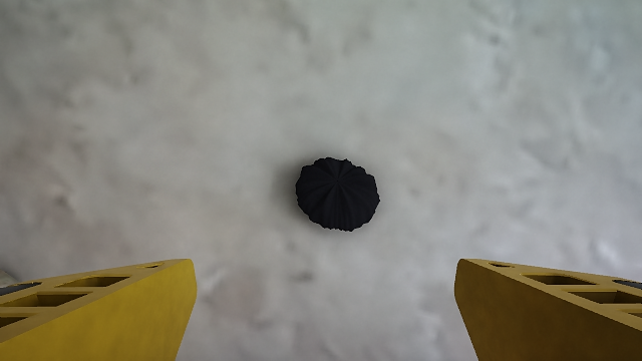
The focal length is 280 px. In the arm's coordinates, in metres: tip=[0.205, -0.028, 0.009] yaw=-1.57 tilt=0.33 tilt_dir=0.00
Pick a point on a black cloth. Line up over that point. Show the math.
Black cloth: pixel (331, 187)
Spot straight below the gripper: (323, 226)
Offset right in the picture: about 0.005 m
Offset up in the picture: about 0.027 m
Picture right, in the arm's axes = (cos(yaw), sin(yaw)) = (cos(-1.57), sin(-1.57)) = (0.001, -1.000)
Picture up, in the arm's axes = (-sin(yaw), cos(yaw)) = (1.000, 0.001)
Move = offset right * picture right + offset up * picture up = 0.005 * (0.001, -1.000) + 0.027 * (1.000, 0.001) = (0.027, -0.005) m
Target = tip + move = (0.205, -0.028) + (0.027, -0.005) = (0.232, -0.033) m
Distance to move = sqrt(0.027^2 + (-0.005)^2) = 0.027 m
Lined up already (within 0.02 m)? 0.027 >= 0.02, so no
